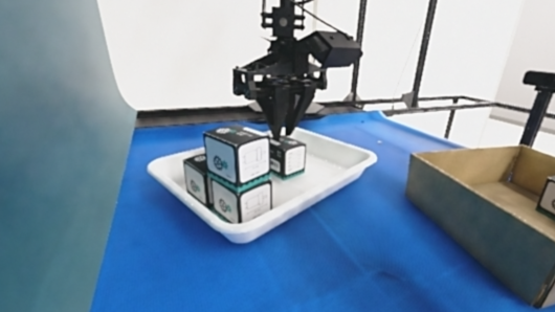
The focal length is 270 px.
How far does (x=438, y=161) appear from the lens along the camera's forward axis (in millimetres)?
379

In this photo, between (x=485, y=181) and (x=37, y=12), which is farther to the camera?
(x=485, y=181)

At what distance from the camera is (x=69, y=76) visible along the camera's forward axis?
400mm

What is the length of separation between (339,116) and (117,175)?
1.877 ft

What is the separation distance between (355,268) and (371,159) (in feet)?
0.65

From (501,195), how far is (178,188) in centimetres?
47.5

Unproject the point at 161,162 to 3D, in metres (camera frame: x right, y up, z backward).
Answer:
(-0.159, -0.010, -0.414)

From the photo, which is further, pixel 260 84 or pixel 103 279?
pixel 260 84

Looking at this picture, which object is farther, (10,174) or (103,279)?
(103,279)

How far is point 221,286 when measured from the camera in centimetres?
25.6

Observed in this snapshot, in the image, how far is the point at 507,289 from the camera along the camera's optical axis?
0.750 feet

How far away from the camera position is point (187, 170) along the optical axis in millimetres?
373

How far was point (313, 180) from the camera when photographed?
431 millimetres

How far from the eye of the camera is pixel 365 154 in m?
0.44

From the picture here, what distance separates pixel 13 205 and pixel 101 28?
56.5 cm

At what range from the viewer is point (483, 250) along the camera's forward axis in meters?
0.26

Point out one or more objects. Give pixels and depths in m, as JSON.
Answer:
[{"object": "black box", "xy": [248, 166], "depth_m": 0.292}, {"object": "white plastic tray", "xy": [324, 162], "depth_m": 0.495}, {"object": "brown cardboard box", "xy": [471, 178], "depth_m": 0.402}]

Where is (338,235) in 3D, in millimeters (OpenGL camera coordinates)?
(78, -95, -313)
